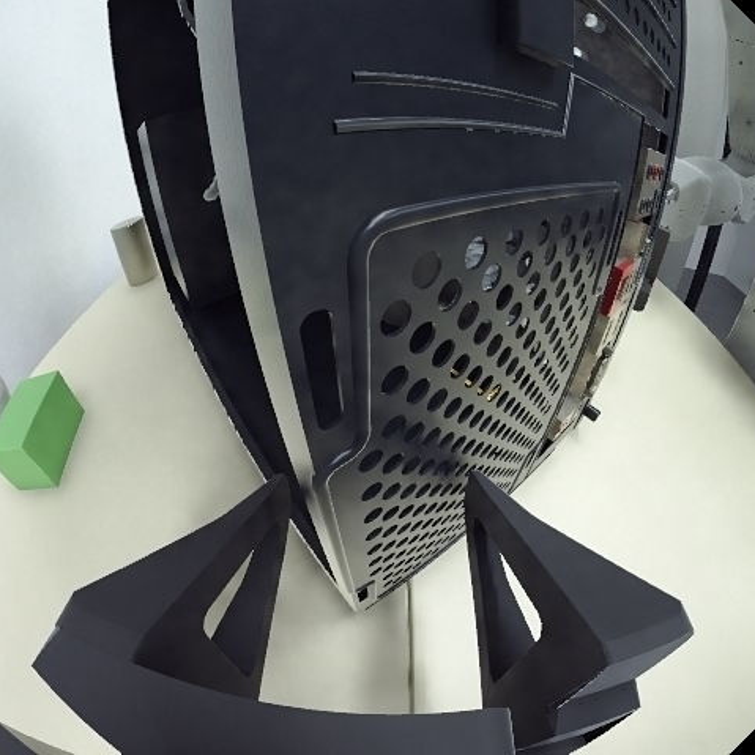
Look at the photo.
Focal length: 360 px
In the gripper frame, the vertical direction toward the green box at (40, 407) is down.
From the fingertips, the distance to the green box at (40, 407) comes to 24.7 cm.
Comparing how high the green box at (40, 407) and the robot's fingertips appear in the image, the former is higher.
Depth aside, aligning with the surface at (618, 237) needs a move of 7.7 cm right and 8.1 cm up.
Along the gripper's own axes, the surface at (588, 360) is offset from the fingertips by 10.7 cm right, 1.7 cm up and 7.0 cm forward.
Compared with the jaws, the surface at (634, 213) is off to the right.
